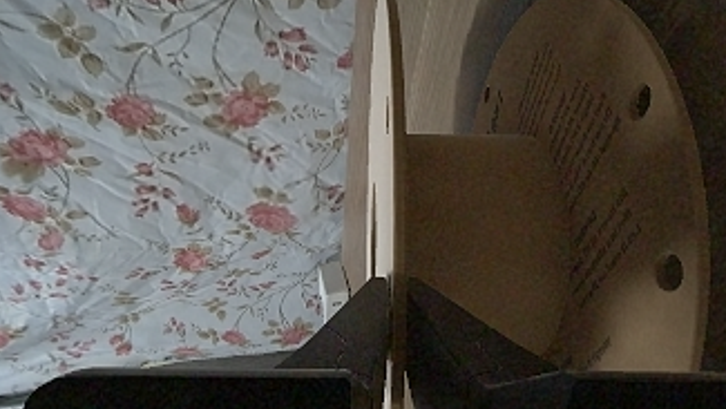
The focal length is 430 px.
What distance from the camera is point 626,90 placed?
0.114m

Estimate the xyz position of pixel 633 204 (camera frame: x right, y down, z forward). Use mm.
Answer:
(69, 1, 109)

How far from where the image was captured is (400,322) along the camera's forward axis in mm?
87

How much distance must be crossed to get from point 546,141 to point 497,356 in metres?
0.117

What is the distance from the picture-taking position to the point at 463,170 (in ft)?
0.491

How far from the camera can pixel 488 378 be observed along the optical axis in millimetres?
57

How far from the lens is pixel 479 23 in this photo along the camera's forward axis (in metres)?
0.247

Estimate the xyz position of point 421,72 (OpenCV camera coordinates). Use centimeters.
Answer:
(4.5, -9.9, 33.2)

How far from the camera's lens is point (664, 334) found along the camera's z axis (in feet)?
0.315

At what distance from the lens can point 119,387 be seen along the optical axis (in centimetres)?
3.5

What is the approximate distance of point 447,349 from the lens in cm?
6.7

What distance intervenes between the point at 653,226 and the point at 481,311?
59 millimetres

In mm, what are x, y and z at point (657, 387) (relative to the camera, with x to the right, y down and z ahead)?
(25, 15, 35)

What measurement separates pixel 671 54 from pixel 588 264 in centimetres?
7.6

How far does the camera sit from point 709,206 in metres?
0.137
